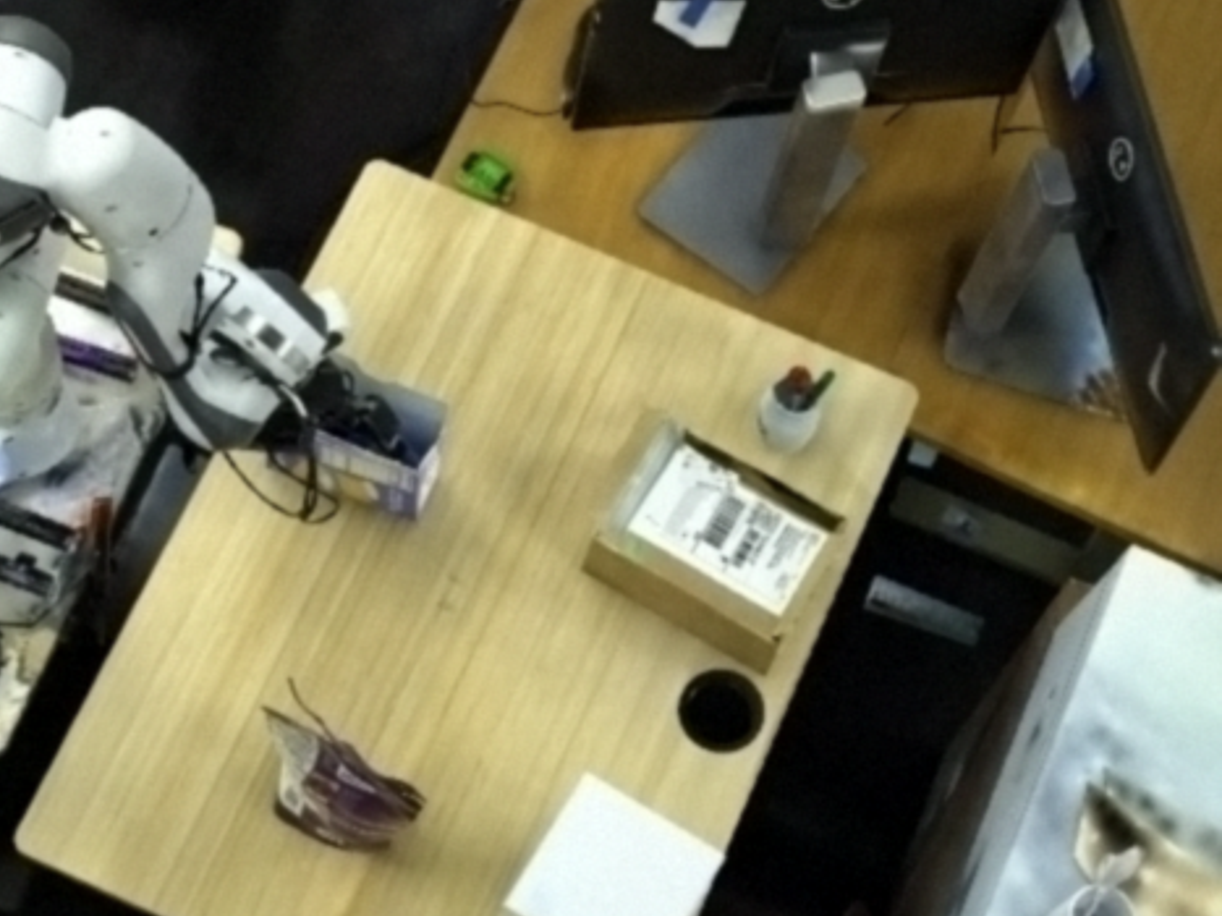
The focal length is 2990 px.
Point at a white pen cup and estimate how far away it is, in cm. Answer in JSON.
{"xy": [781, 425], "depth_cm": 326.8}
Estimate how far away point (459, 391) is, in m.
3.348
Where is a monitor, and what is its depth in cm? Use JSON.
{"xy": [1105, 307], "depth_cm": 343.4}
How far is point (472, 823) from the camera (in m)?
3.158
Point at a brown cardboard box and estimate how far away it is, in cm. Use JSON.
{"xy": [676, 511], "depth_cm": 317.0}
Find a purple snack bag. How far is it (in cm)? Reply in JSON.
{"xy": [328, 804], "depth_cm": 305.4}
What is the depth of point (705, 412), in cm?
334.9
